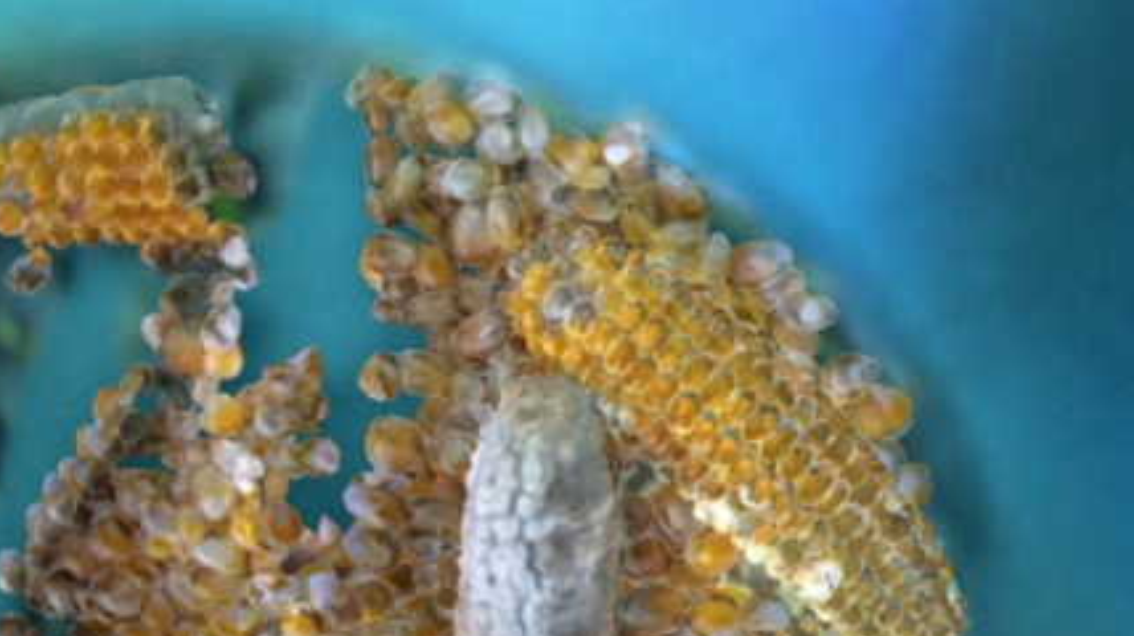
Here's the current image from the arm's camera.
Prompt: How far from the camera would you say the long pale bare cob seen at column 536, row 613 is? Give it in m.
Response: about 0.11 m

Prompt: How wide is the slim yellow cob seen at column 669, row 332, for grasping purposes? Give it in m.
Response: about 0.03 m

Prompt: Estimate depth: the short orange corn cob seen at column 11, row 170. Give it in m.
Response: about 0.12 m

